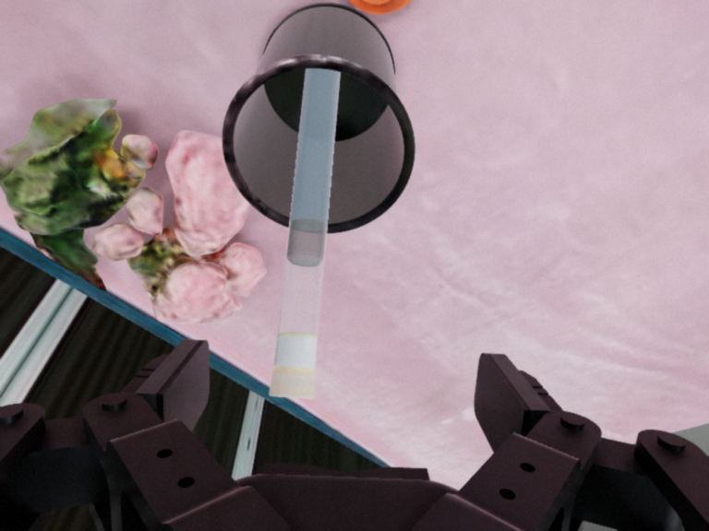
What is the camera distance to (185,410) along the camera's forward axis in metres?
0.126

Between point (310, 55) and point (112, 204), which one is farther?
point (112, 204)

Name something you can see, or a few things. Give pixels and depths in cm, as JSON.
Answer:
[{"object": "tube", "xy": [314, 213], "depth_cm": 22.8}]

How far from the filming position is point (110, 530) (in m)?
0.092

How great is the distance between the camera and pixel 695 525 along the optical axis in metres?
0.080

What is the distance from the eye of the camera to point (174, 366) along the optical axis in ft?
0.404

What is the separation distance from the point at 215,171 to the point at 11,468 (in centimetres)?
21.0

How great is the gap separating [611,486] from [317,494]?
0.064 meters

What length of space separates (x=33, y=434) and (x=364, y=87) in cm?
25.9

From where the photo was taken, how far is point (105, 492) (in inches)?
3.90

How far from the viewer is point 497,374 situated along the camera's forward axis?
5.18 inches

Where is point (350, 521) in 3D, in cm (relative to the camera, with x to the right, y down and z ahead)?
(-0.1, 4.1, 7.4)

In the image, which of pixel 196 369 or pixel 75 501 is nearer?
pixel 75 501

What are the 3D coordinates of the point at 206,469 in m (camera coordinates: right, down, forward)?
(-0.024, 0.033, 0.075)

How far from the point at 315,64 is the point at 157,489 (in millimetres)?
167

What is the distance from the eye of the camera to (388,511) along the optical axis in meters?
0.077

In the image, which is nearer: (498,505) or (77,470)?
(498,505)

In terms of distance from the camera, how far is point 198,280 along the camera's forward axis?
0.336m
